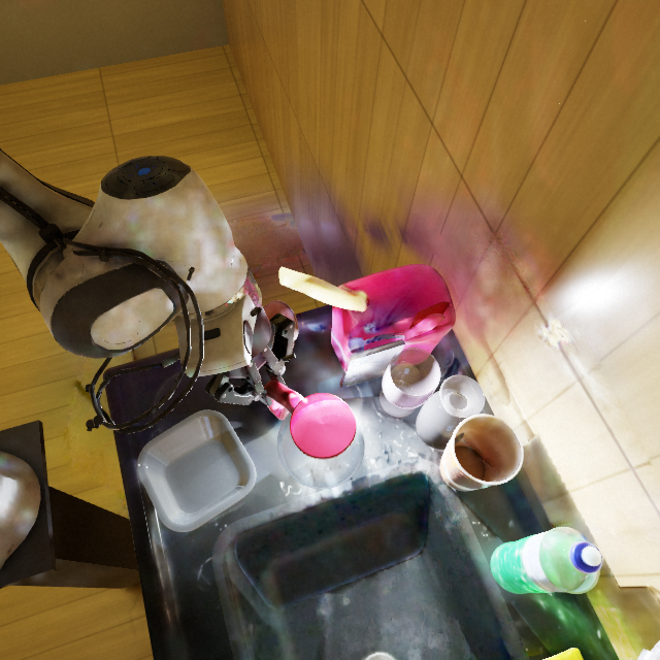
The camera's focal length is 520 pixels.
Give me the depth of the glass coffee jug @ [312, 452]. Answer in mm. 616 mm
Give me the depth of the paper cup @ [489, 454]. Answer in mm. 705 mm
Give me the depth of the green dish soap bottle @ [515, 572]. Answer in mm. 588 mm
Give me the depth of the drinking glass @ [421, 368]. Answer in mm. 720 mm
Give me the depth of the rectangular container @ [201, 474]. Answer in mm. 710 mm
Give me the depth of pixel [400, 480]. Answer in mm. 733 mm
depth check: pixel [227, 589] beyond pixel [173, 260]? yes
